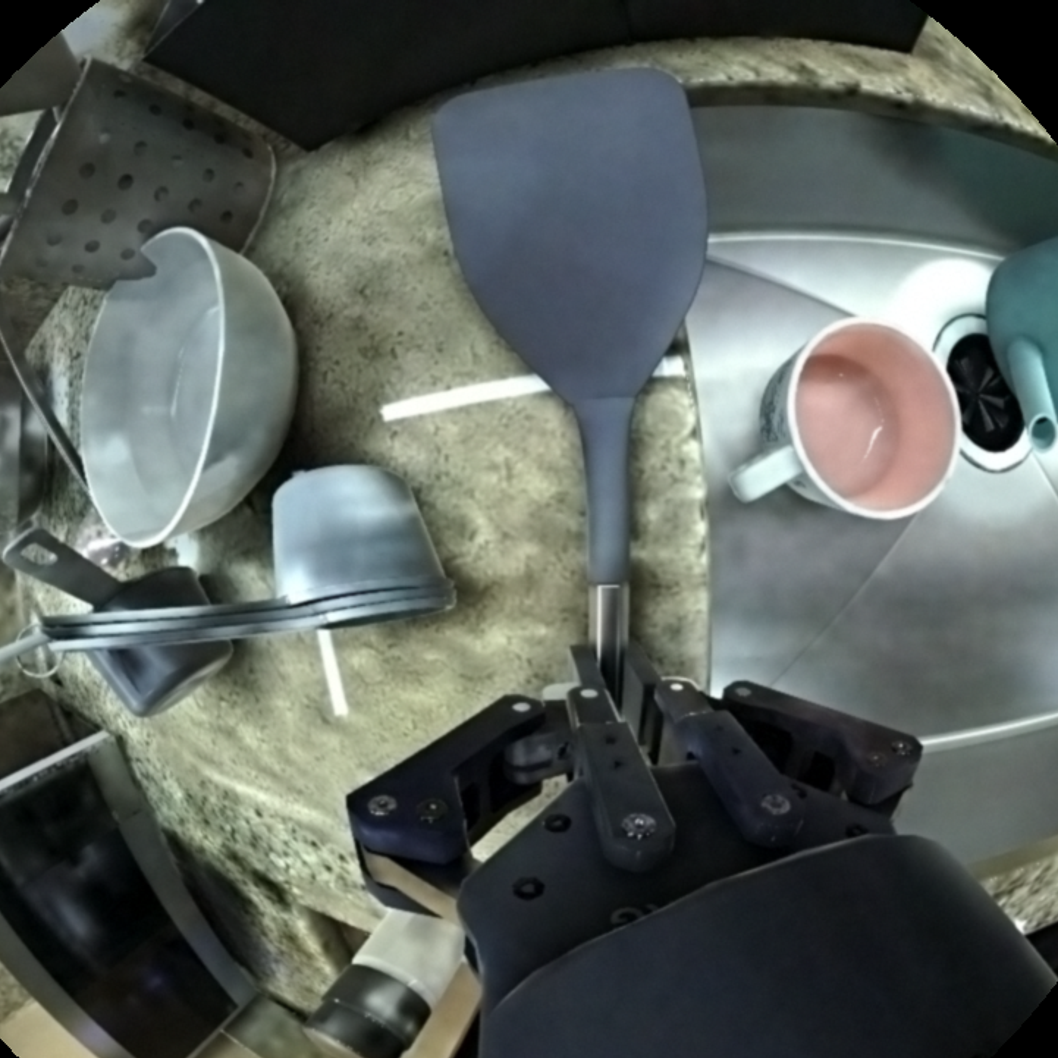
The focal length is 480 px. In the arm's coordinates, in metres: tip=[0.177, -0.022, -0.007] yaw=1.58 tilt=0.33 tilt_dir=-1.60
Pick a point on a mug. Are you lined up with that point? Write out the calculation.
Mug: pixel (889, 443)
Spot straight below the gripper: (605, 660)
Error right in the image ≈ 0.174 m
Error up in the image ≈ 0.096 m
Image right, in the arm's axes = (cos(yaw), sin(yaw)) = (cos(1.58), sin(1.58)) = (-0.009, 1.000)
Image up, in the arm's axes = (-sin(yaw), cos(yaw)) = (-1.000, -0.009)
Move = error right * image right + error up * image up = 0.174 * (-0.009, 1.000) + 0.096 * (-1.000, -0.009) = (-0.098, 0.173) m
Goal = tip + move = (0.177, -0.022) + (-0.098, 0.173) = (0.079, 0.151) m
Length of the move = sqrt((-0.098)^2 + 0.173^2) = 0.199 m
Lined up (within 0.02 m)? 0.199 >= 0.02, so no
